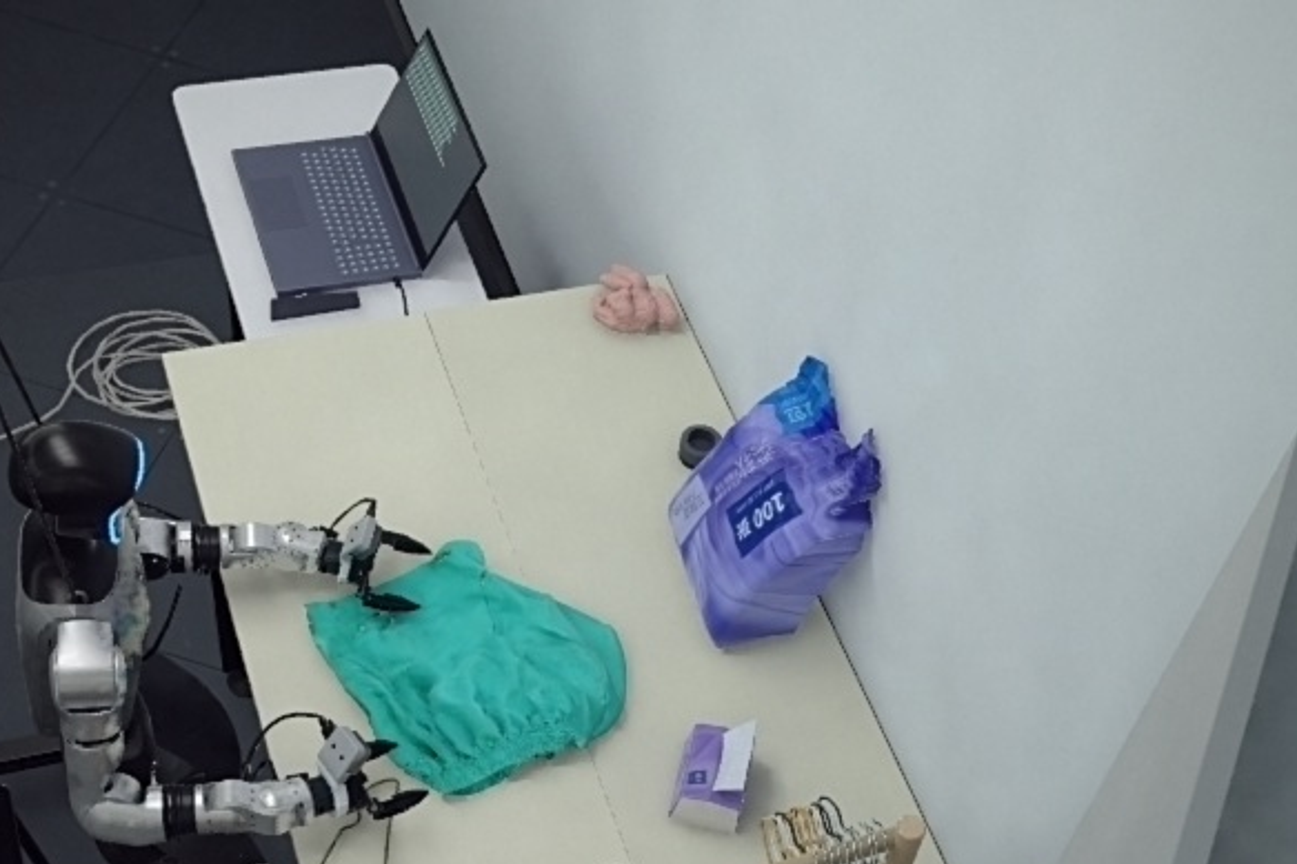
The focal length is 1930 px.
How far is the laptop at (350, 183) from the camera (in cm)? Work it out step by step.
True size ≈ 42.0 cm
Opposite edges: (253, 225), (473, 132)
Size in pixels = √((473 - 253)² + (225 - 132)²) = 239 px
Depth = focal length · true size / size in pixels = 1930 · 42.0 / 239 = 339.2 cm
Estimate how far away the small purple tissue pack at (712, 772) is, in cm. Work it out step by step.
True size ≈ 13.3 cm
Opposite edges: (702, 826), (722, 726)
Size in pixels = √((722 - 702)² + (826 - 726)²) = 102 px
Depth = focal length · true size / size in pixels = 1930 · 13.3 / 102 = 251.7 cm
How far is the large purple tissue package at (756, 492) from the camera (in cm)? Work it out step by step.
True size ≈ 25.0 cm
Opposite edges: (710, 452), (841, 566)
Size in pixels = √((841 - 710)² + (566 - 452)²) = 174 px
Depth = focal length · true size / size in pixels = 1930 · 25.0 / 174 = 277.3 cm
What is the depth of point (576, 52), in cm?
331.2
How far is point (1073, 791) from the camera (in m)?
2.146
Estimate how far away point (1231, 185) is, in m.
1.644
